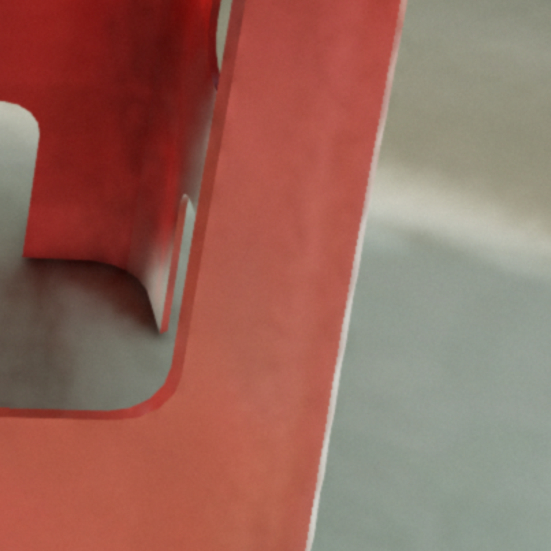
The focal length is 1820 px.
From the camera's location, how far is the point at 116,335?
39.38 inches

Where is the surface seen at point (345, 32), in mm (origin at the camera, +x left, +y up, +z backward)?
(-23, 79, -591)

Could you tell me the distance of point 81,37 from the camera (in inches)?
37.31

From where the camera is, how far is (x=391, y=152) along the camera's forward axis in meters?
1.24

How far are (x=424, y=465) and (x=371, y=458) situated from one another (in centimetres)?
3.0

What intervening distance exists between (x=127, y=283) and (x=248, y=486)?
1.222ft

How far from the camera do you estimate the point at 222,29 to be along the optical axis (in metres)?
1.32

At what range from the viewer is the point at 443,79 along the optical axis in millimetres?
1341

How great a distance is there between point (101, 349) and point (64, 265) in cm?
7.5

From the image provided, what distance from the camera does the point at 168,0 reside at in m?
0.93

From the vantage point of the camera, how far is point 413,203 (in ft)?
3.89

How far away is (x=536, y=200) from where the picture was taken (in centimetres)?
122.7

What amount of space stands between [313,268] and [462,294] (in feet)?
1.59

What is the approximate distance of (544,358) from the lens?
1076 mm

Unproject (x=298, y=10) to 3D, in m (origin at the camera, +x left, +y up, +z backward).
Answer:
(-0.007, 0.085, -0.582)

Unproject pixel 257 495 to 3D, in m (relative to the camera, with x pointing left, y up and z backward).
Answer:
(0.007, -0.083, -0.688)
